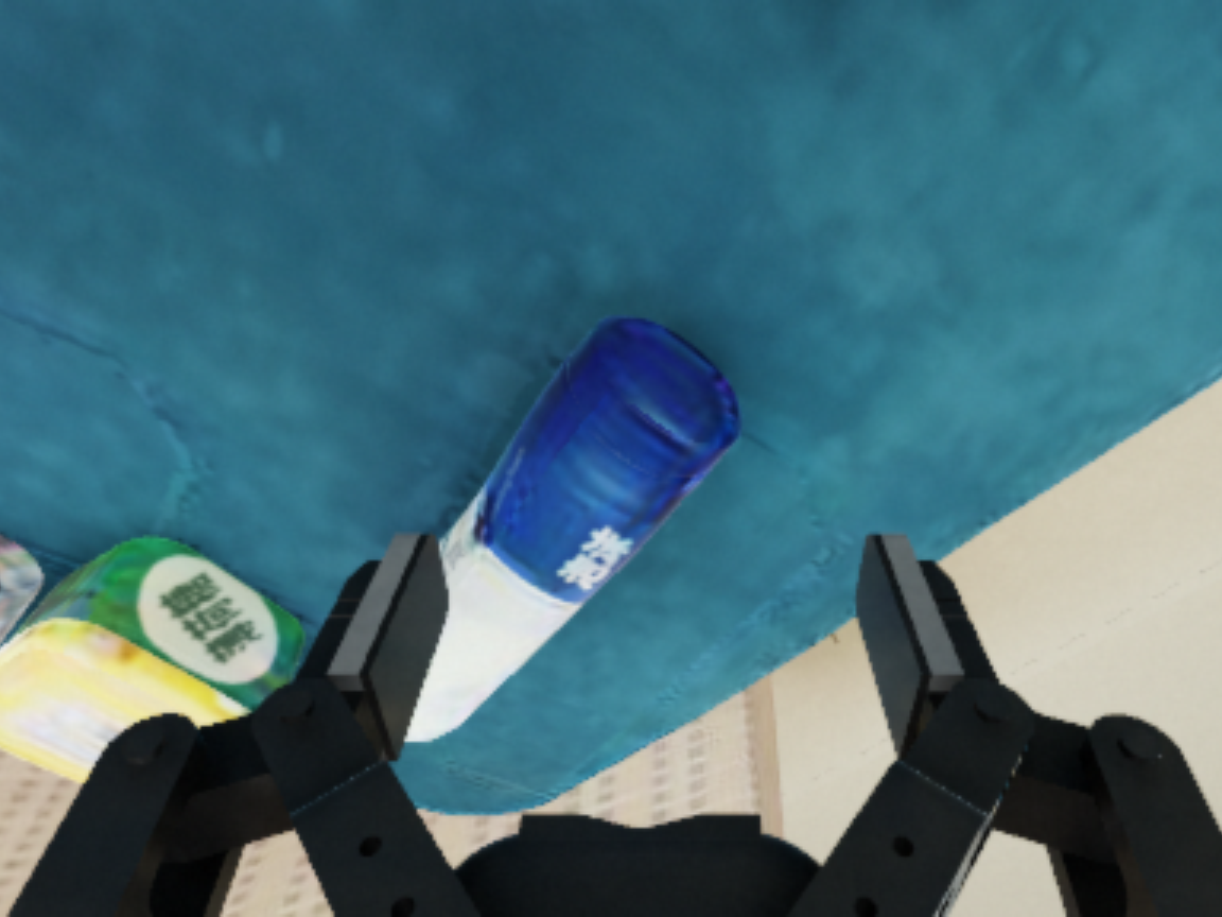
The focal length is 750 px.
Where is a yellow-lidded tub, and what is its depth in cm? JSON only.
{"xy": [151, 609], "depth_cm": 25.0}
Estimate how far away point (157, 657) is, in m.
0.247
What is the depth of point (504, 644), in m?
0.233
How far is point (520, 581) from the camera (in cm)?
21.4
